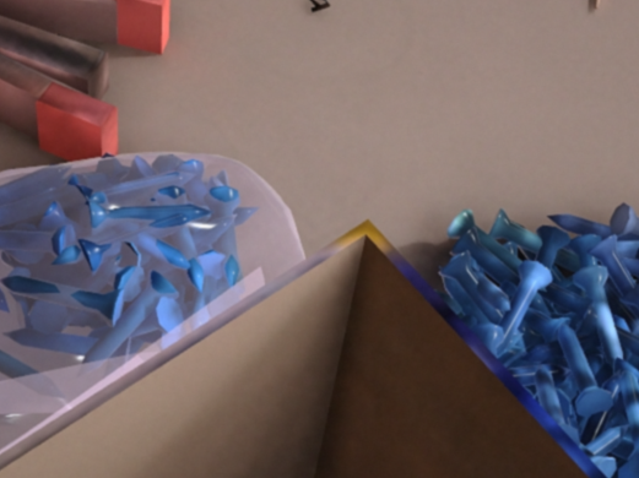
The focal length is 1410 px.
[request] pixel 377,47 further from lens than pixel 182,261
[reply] Yes.
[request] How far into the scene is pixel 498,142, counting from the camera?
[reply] 32.0 cm.
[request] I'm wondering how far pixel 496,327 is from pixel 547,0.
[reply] 11.4 cm.
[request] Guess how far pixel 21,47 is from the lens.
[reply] 30.6 cm.
